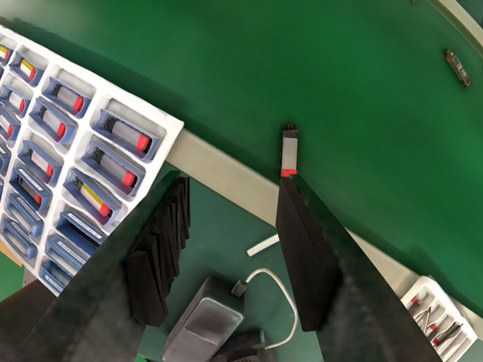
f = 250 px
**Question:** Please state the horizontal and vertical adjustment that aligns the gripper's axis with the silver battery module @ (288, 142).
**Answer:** 59 mm right, then 20 mm down

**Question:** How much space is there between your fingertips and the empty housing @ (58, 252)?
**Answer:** 314 mm

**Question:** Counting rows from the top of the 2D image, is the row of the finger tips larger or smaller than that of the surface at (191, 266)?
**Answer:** smaller

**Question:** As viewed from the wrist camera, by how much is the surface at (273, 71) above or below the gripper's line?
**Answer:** 65 mm up

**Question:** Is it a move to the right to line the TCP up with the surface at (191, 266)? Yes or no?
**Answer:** no

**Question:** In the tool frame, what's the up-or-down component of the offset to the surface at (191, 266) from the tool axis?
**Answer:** 160 mm down

